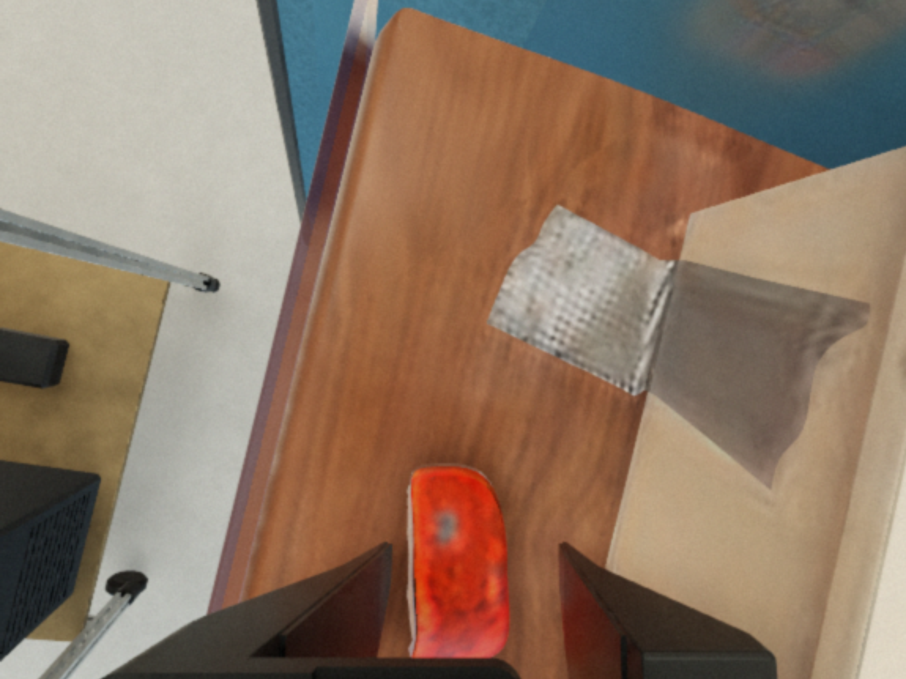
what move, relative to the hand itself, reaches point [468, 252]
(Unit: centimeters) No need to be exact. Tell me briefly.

Reaching point [468, 252] means the fingers travel 0 cm left, 10 cm up and 1 cm forward.

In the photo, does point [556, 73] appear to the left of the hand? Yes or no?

No.

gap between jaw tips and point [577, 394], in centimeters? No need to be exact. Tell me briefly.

Point [577, 394] is located 7 cm from the end effector's fingertips.

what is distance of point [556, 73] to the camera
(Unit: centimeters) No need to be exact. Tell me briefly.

Measured from the camera, point [556, 73] is 19 cm away.

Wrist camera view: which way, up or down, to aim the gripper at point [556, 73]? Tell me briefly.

Aiming the end effector at point [556, 73] requires, in the camera image, a move up.

